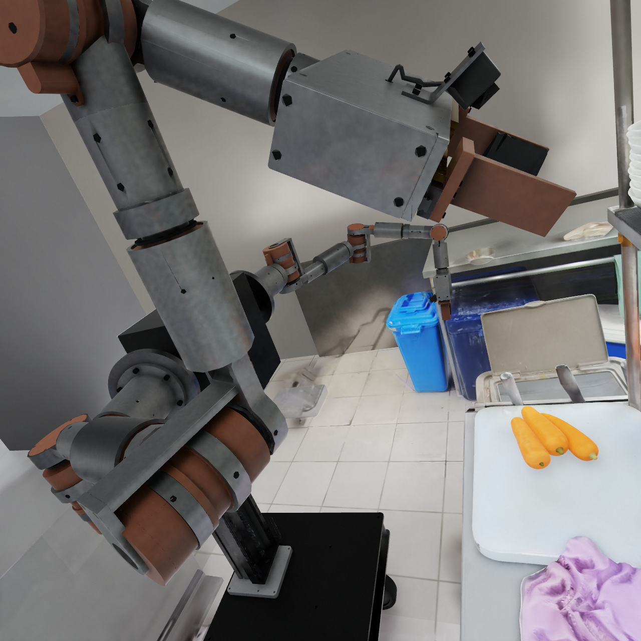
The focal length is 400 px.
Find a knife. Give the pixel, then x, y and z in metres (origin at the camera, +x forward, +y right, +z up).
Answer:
[565,378], at (0.965, 0.597, -0.141)

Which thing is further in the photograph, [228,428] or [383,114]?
[228,428]

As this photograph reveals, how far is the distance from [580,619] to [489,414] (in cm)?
48.2

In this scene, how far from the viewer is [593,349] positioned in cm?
132.1

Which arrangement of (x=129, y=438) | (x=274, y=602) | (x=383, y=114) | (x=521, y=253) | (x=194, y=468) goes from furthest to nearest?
1. (x=521, y=253)
2. (x=274, y=602)
3. (x=129, y=438)
4. (x=194, y=468)
5. (x=383, y=114)

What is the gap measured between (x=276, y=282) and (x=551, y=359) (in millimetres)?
976

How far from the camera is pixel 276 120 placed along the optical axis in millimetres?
196

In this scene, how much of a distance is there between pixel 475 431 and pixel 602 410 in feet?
0.929

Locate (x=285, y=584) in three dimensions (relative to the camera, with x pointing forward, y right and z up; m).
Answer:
(1.305, -0.115, -0.868)

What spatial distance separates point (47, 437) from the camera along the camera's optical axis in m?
0.562

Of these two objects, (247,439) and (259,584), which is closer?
(247,439)

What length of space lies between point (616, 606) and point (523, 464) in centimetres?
29.7

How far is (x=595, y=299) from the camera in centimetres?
131.2

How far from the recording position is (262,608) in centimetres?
125.8

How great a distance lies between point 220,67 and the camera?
0.765 ft

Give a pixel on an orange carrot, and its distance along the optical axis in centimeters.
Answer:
(554,438), 82.3 centimeters

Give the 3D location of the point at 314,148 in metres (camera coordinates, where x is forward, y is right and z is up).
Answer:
(0.200, -0.003, 0.087)

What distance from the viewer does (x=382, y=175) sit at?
19.9 cm

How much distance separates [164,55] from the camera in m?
0.237
